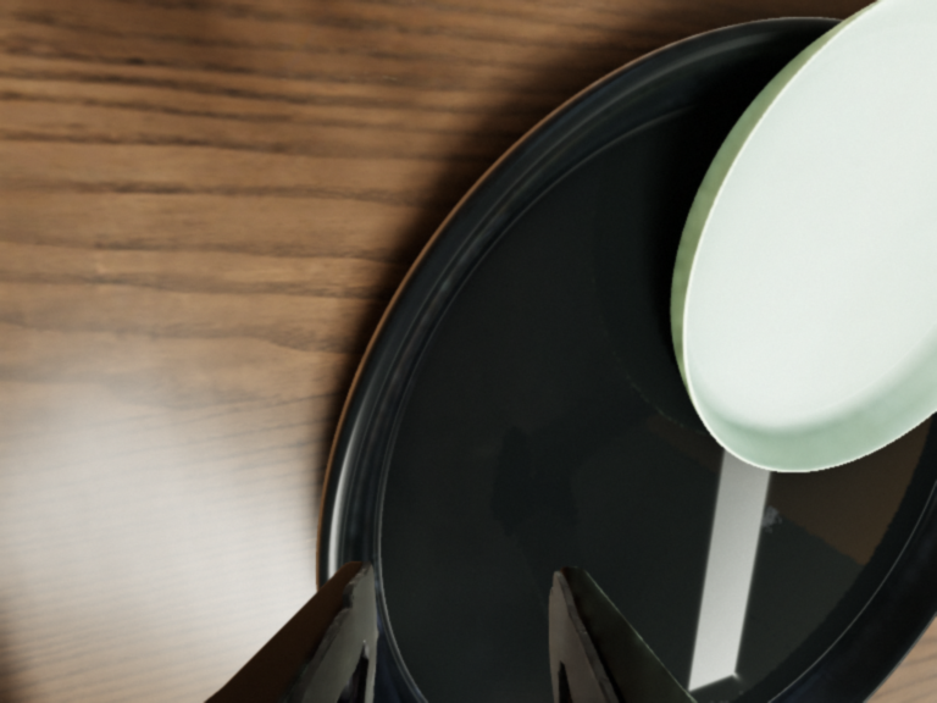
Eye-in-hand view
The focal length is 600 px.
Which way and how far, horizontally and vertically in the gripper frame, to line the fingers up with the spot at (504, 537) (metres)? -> right by 0.012 metres, then down by 0.086 metres
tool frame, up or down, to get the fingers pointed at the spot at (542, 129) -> up
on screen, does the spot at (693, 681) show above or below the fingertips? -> below
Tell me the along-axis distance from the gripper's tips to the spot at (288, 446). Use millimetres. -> 93 millimetres
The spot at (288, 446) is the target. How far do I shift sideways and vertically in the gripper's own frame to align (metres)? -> left by 0.058 metres, then down by 0.033 metres
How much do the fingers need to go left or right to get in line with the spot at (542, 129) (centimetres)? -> right by 2.0 centimetres
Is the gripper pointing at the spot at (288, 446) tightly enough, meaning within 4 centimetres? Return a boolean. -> false
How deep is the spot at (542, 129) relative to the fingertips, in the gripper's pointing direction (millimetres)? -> 111 millimetres
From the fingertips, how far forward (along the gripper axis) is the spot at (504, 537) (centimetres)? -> 11.3 centimetres
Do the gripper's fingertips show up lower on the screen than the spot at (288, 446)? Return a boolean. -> true
